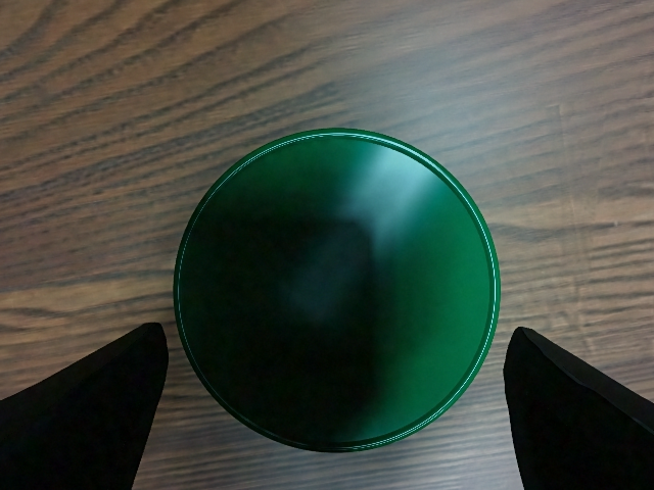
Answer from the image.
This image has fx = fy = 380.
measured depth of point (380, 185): 7.4 cm.
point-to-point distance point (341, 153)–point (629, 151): 15.2 cm.
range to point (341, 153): 7.4 cm.
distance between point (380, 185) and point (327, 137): 1.4 cm.
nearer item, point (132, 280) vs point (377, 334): Point (377, 334).
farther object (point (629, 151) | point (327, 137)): Point (629, 151).
